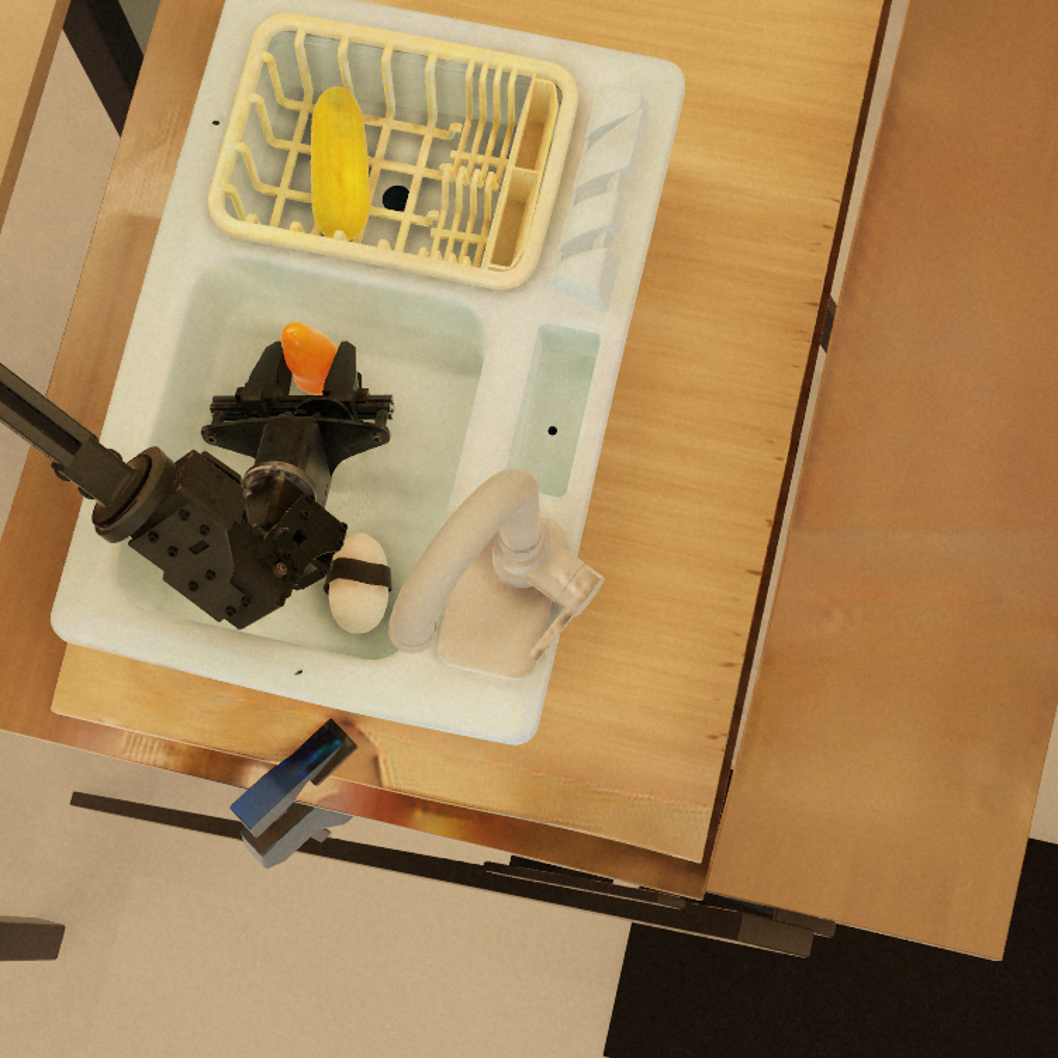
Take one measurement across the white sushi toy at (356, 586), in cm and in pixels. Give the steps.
Physical size ~ 5.2 cm
Opposite edges: (343, 628), (373, 539)
Apparent size = sqrt((373 - 343)**2 + (628 - 539)**2) = 94 px
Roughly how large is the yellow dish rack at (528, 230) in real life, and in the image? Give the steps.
Physical size ~ 18.5 cm
Opposite edges: (229, 117), (559, 183)
Apparent size = sqrt((559 - 229)**2 + (183 - 117)**2) = 337 px
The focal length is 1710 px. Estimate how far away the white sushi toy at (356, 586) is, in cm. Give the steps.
Depth = focal length * physical size / apparent size = 1710 * 5.2 / 94 = 94.6 cm
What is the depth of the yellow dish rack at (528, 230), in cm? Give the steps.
Depth = focal length * physical size / apparent size = 1710 * 18.5 / 337 = 93.9 cm
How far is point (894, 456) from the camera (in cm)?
89.0
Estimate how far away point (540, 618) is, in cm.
87.3
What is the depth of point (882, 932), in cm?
84.5
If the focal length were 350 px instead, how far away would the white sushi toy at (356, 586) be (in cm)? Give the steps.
Depth = focal length * physical size / apparent size = 350 * 5.2 / 94 = 19.4 cm
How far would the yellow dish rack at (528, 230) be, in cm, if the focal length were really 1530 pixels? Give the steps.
Depth = focal length * physical size / apparent size = 1530 * 18.5 / 337 = 84.0 cm
